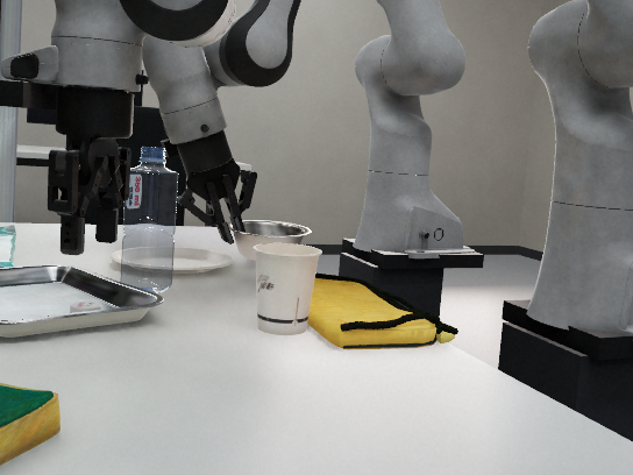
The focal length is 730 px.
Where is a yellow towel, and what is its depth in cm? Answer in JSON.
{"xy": [336, 298], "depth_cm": 89.9}
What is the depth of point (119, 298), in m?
0.831
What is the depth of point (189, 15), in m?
0.638
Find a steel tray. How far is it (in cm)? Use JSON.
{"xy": [43, 303], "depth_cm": 81.6}
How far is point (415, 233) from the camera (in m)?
1.265
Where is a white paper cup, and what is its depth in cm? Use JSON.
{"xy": [281, 299], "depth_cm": 76.1}
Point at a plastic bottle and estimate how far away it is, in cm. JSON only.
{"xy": [143, 267], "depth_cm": 87.6}
